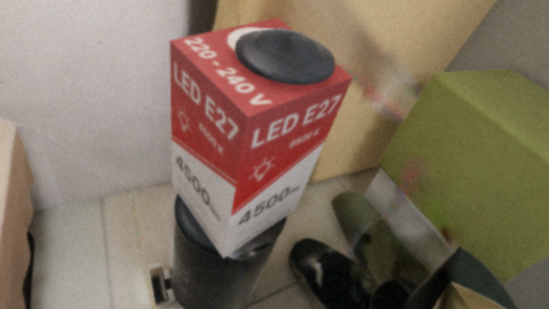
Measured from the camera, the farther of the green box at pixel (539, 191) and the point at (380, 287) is the point at (380, 287).
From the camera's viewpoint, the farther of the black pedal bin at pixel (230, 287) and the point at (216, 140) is the black pedal bin at pixel (230, 287).
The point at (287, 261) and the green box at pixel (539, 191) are 0.48 m apart.
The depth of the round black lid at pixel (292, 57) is 0.28 m.
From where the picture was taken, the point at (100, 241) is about 0.64 m away.
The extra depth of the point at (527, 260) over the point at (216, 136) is 0.13 m.
